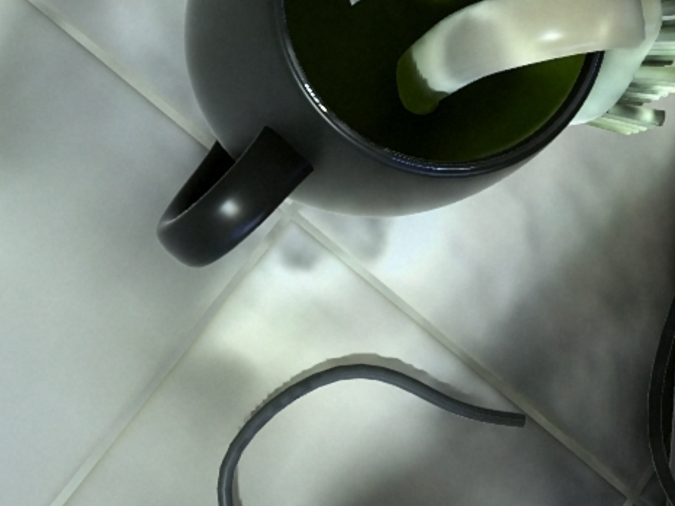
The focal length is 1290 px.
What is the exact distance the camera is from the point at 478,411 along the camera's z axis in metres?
0.413

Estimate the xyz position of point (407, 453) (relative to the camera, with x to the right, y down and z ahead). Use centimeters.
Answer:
(2.2, 6.3, 41.4)

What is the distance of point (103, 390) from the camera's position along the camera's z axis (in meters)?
0.388

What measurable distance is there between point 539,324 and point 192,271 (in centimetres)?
11.6

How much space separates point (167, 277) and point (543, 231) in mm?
125

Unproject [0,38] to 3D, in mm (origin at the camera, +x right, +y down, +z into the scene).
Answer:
(-98, -63, 378)

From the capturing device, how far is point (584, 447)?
431 mm

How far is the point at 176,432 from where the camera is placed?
1.293 feet

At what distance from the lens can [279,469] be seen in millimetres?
403

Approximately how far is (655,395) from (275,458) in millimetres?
124

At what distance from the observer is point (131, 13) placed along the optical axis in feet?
1.272

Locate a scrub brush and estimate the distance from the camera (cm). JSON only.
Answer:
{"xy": [608, 19], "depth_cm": 29.9}

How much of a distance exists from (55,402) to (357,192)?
123 mm

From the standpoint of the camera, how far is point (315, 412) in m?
0.406

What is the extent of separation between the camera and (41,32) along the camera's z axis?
0.381m
